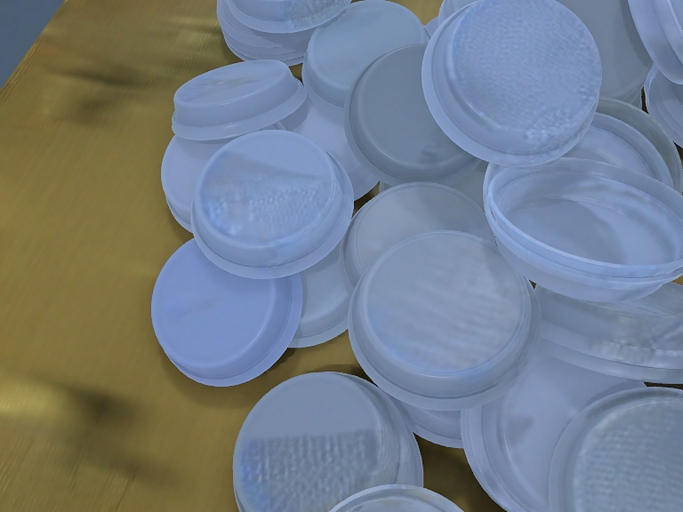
Please determine how far apart point (350, 467) and the white lid located at (462, 295) are.
(A) 8.5cm
(B) 17.6cm
A
What depth does the camera see the white lid located at (462, 295) at?
(A) 13.7cm
(B) 62.0cm
(C) 37.5cm
(D) 22.7cm
D
Tell me the distance between point (220, 313) and point (469, 278).
(A) 8.5cm
(B) 12.0cm
B
Depth-wise, point (220, 313) or point (350, 467): which comes first?
(A) point (220, 313)
(B) point (350, 467)
B
